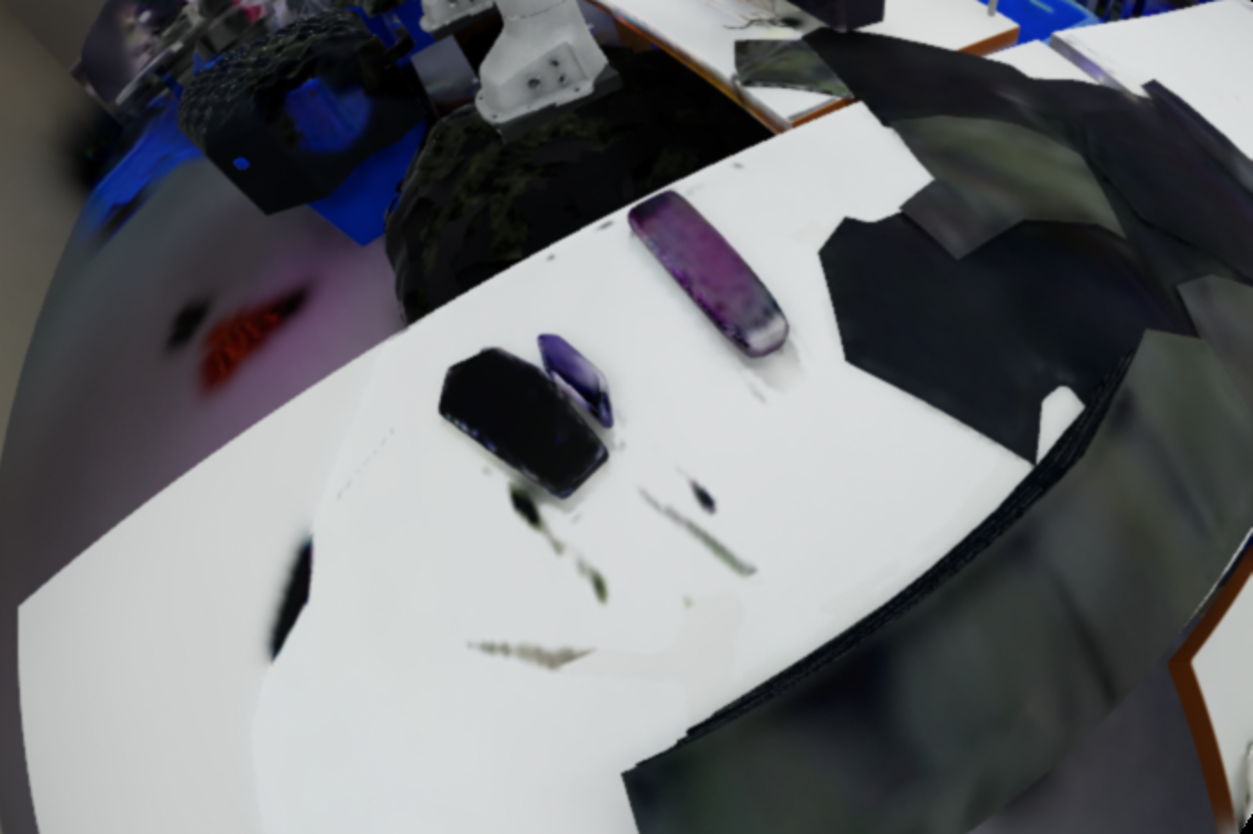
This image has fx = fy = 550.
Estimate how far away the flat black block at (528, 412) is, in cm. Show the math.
True span ≈ 9.0 cm
Opposite edges: (496, 456), (551, 382)
Span in pixels = √((551 − 496)² + (456 − 382)²) = 92 px
Distance = focal length × true span ÷ span in pixels = 550 × 9.0 ÷ 92 = 53.8 cm
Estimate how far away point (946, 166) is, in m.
0.51
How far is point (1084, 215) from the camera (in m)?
0.42
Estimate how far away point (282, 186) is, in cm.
157.9
